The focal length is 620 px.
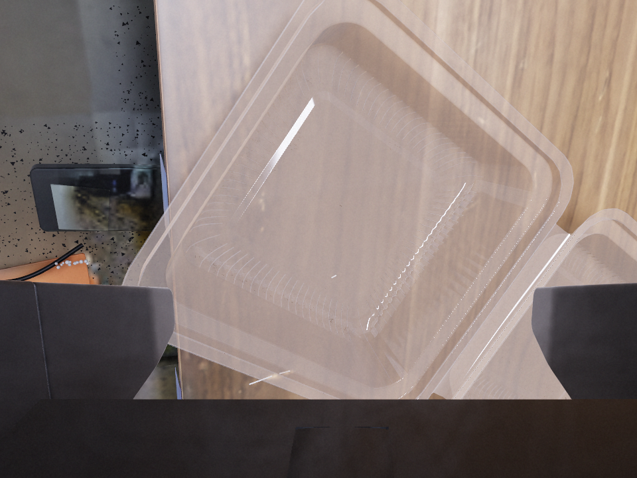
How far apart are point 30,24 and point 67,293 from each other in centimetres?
100.7

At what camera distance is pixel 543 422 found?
0.045 metres

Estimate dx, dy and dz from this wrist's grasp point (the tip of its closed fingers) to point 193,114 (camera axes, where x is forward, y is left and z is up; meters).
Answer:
(0.085, 0.055, 0.062)

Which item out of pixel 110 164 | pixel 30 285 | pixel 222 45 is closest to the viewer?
pixel 30 285

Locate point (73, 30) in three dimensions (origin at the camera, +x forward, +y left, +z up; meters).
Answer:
(0.988, 0.380, 0.326)

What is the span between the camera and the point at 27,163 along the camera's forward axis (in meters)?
1.038

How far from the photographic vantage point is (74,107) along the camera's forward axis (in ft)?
3.376

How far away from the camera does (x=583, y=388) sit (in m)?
0.117

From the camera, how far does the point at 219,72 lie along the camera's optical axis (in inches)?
9.04

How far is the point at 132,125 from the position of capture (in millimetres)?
1067

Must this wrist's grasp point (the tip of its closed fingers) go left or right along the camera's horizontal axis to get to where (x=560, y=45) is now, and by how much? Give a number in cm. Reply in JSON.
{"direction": "right", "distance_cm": 10.1}

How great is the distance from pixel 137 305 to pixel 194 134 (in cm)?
12.0

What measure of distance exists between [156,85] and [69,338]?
3.333 ft

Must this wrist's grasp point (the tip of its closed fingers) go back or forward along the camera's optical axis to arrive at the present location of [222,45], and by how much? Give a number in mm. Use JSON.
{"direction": "forward", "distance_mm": 79}

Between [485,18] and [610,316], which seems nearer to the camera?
[610,316]

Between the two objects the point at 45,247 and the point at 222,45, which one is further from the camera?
the point at 45,247

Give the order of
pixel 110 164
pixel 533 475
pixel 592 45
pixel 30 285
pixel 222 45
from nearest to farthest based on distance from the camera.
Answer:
1. pixel 533 475
2. pixel 30 285
3. pixel 222 45
4. pixel 592 45
5. pixel 110 164

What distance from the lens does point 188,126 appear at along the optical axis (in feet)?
0.765

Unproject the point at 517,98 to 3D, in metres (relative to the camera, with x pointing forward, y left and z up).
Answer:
(0.275, -0.091, 0.064)

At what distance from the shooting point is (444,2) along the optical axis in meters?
0.247

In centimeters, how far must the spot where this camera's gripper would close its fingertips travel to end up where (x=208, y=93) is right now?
11.9

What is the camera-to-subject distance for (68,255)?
1095 mm

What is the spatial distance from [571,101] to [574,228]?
68 mm

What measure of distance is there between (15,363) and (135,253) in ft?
3.601

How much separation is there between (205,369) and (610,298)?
0.201 meters

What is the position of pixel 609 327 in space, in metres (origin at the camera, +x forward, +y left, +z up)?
(0.106, -0.052, -0.016)
